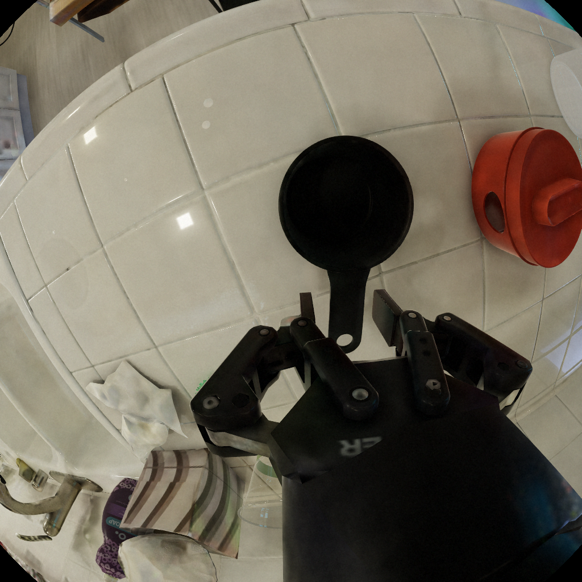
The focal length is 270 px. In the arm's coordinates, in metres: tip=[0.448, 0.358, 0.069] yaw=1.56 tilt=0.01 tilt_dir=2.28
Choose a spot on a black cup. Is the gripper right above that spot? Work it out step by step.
Black cup: pixel (319, 203)
Where the gripper would land: (330, 280)
Offset right in the image ≈ -0.009 m
Offset up in the image ≈ 0.063 m
Image right, in the arm's axes = (cos(yaw), sin(yaw)) = (cos(1.56), sin(1.56)) = (0.011, 1.000)
Image up, in the arm's axes = (-sin(yaw), cos(yaw)) = (-1.000, 0.011)
Move = offset right × image right + offset up × image up = -0.009 × (0.011, 1.000) + 0.063 × (-1.000, 0.011) = (-0.063, -0.008) m
Goal = tip + move = (0.448, 0.358) + (-0.063, -0.008) = (0.385, 0.350) m
Length of the move = √((-0.063)² + (-0.008)²) = 0.064 m
Lined up (within 0.02 m)? 0.064 ≥ 0.02, so no
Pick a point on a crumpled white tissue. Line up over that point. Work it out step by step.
Crumpled white tissue: pixel (125, 386)
Where the gripper would land: (330, 280)
Offset right in the image ≈ -0.222 m
Offset up in the image ≈ -0.106 m
Image right, in the arm's axes = (cos(yaw), sin(yaw)) = (cos(1.56), sin(1.56)) = (0.011, 1.000)
Image up, in the arm's axes = (-sin(yaw), cos(yaw)) = (-1.000, 0.011)
Move = offset right × image right + offset up × image up = -0.222 × (0.011, 1.000) + (-0.106) × (-1.000, 0.011) = (0.104, -0.223) m
Goal = tip + move = (0.448, 0.358) + (0.104, -0.223) = (0.552, 0.135) m
Length of the move = √(0.104² + (-0.223)²) = 0.246 m
Lined up before moving (within 0.02 m)? 0.246 ≥ 0.02, so no
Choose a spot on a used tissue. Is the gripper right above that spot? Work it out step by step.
Used tissue: pixel (142, 441)
Where the gripper would land: (330, 280)
Offset right in the image ≈ -0.235 m
Offset up in the image ≈ -0.199 m
Image right, in the arm's axes = (cos(yaw), sin(yaw)) = (cos(1.56), sin(1.56)) = (0.011, 1.000)
Image up, in the arm's axes = (-sin(yaw), cos(yaw)) = (-1.000, 0.011)
Move = offset right × image right + offset up × image up = -0.235 × (0.011, 1.000) + (-0.199) × (-1.000, 0.011) = (0.196, -0.237) m
Goal = tip + move = (0.448, 0.358) + (0.196, -0.237) = (0.644, 0.121) m
Length of the move = √(0.196² + (-0.237)²) = 0.308 m
Lined up (within 0.02 m)? 0.308 ≥ 0.02, so no
